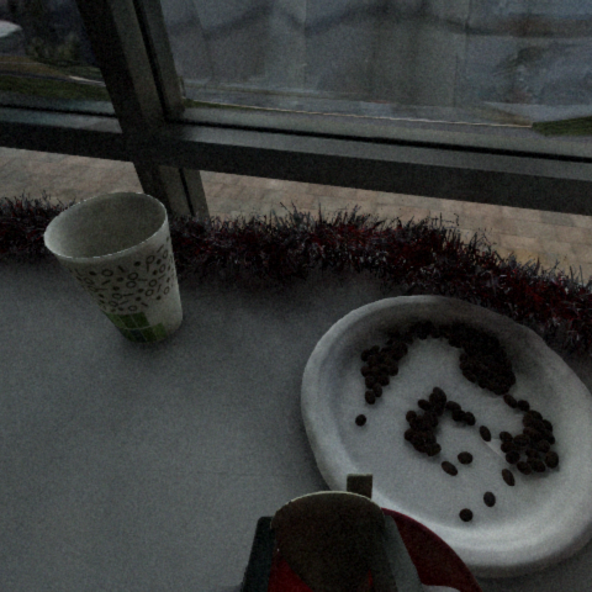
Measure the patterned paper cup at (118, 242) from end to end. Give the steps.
Physical size ≈ 12.7 cm
Edges: (83, 201), (182, 316)
Size in the image = sqrt((182 - 83)^2 + (316 - 201)^2) = 152 px
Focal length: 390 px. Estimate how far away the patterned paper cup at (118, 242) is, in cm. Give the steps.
Distance from the camera = focal length * physical size / size in the image = 390 * 12.7 / 152 = 32.6 cm
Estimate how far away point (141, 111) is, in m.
0.524
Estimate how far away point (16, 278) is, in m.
0.427
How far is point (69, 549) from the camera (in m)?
0.247
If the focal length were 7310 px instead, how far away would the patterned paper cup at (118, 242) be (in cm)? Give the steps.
Distance from the camera = focal length * physical size / size in the image = 7310 * 12.7 / 152 = 610.8 cm
